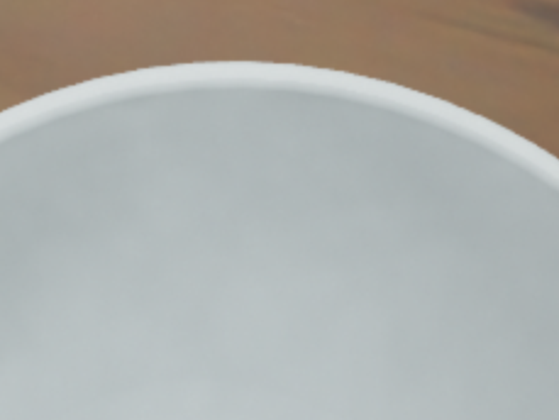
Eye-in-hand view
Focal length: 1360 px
Determine whether pixel 362,387 is positioned at a distance of less than 400 millimetres from the camera.

yep

Say the depth of pixel 20,194.

121 millimetres or so.

Say how far pixel 362,387 is from pixel 548,306.

It's about 35 millimetres.

How far back from the lens is pixel 526,152?

Somewhere near 121 millimetres.

Would you say pixel 367,291 lies more than 230 millimetres from where the camera is?

nope

In this picture, how far from the camera is pixel 548,306?

Close to 129 millimetres.

camera to pixel 443,272 distance pls

About 135 millimetres.

